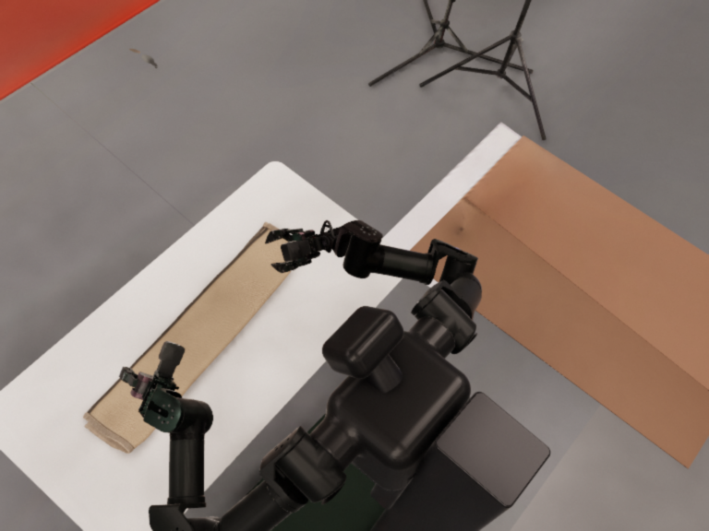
[request] Compare the depth of the surface at (256, 87) and the surface at (92, 381); which is closer to the camera? Reply in plain English.
[reply] the surface at (92, 381)
[request] depth of the surface at (45, 227)
Reply in plain English.
[reply] It's 3.24 m away.
[request] Depth of the surface at (358, 514) from the viewer? Reply in plain English.
[reply] It's about 2.47 m away.
